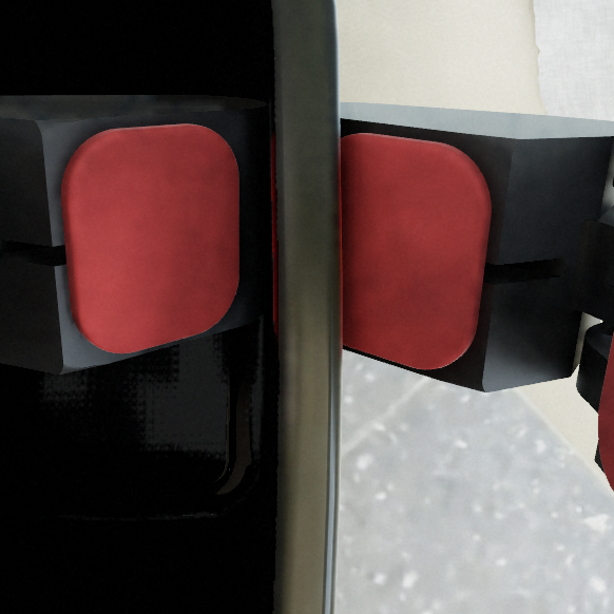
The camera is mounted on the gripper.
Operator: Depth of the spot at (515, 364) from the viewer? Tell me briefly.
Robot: 115 mm or so.
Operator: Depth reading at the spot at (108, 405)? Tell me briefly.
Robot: That's 342 mm.
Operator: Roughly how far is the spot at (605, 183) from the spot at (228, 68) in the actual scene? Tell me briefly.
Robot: Somewhere around 129 mm.
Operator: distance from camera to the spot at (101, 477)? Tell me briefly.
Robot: 343 mm from the camera.
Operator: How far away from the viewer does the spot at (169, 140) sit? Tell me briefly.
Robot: Close to 114 mm.
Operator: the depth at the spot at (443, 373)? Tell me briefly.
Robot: Somewhere near 118 mm.
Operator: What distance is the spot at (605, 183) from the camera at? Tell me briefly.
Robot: 110 mm from the camera.
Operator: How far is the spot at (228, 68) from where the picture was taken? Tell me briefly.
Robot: Maybe 211 mm.
